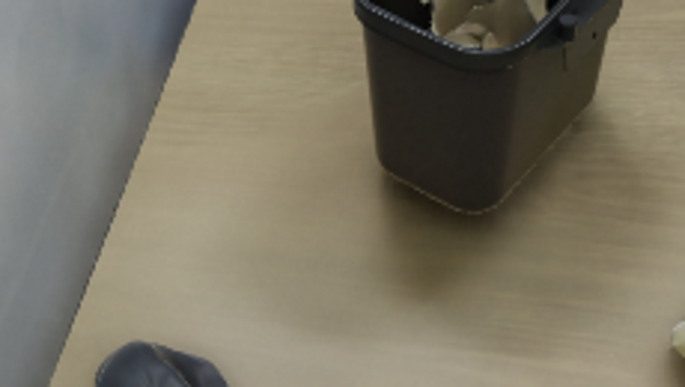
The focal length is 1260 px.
> What's the z-distance of the surface at column 135, row 358 from the camera in centimetres? Just the number.
75.6
> Which of the two, the surface at column 105, row 373 or the surface at column 293, row 174, is further from the camera?
surface at column 293, row 174
> What depth does the camera see the surface at column 498, row 337 at in centimetres? Just the number.
80.7
> Distance from the surface at column 498, row 337 to the black bin @ column 480, row 135 in centimetres? Just the number.
13.0
> distance the surface at column 293, row 174 and the surface at column 233, row 203
Measure in centimetres. Just the number.
5.0
> From this vantage point, how far off is the surface at column 144, row 337 in centimetres? Just the number.
82.0
